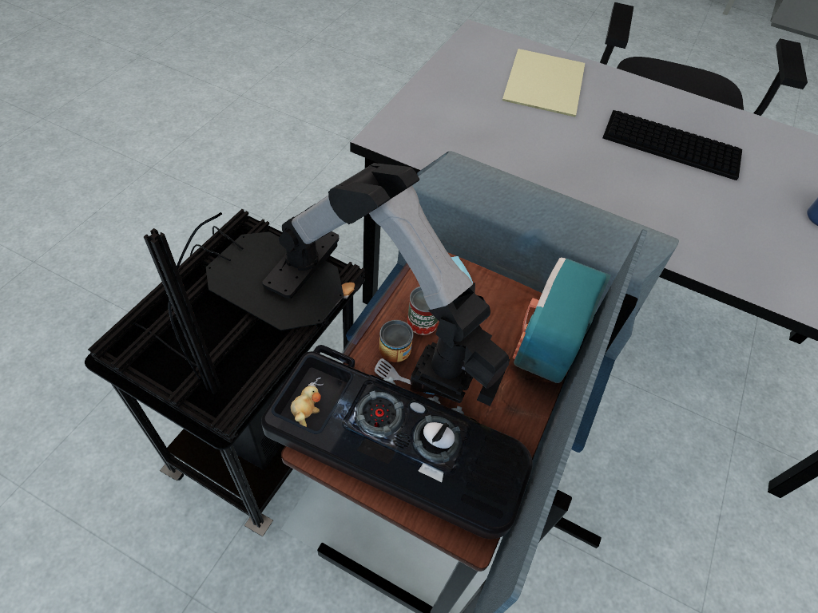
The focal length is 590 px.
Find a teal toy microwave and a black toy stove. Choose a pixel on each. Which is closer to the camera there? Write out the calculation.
Teal toy microwave: at (572, 288), depth ≈ 112.7 cm
Black toy stove: at (479, 501), depth ≈ 97.8 cm
Compare the depths: 97.8 < 112.7
Answer: black toy stove
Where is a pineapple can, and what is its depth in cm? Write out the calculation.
Location: (399, 340)
Edges: (396, 320), (396, 362)
Size in pixels = 362 − 320 = 42 px
True size ≈ 8.3 cm
Depth = focal length × true size ÷ size in pixels = 590 × 8.3 ÷ 42 = 116.6 cm
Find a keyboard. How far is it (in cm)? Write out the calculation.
Location: (691, 150)
Edges: (607, 123), (740, 164)
Size in pixels = √((740 − 607)² + (164 − 123)²) = 139 px
True size ≈ 35.6 cm
Depth = focal length × true size ÷ size in pixels = 590 × 35.6 ÷ 139 = 151.1 cm
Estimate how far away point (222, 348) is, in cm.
116.2
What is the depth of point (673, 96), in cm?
176.0
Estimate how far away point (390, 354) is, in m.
1.16
